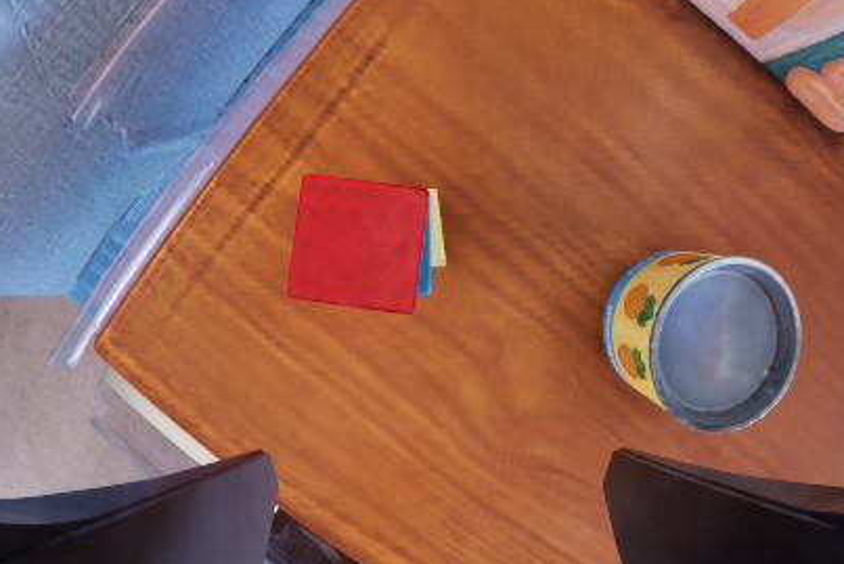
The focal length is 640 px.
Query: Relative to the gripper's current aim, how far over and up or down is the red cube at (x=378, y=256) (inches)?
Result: Left 0.6 inches, then up 0.7 inches.
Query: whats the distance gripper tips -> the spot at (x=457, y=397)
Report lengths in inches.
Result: About 6.0 inches.
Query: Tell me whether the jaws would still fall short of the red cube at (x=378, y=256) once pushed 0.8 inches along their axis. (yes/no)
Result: Yes.
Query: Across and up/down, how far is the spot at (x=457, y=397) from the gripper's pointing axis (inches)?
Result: Right 0.4 inches, then down 3.8 inches.
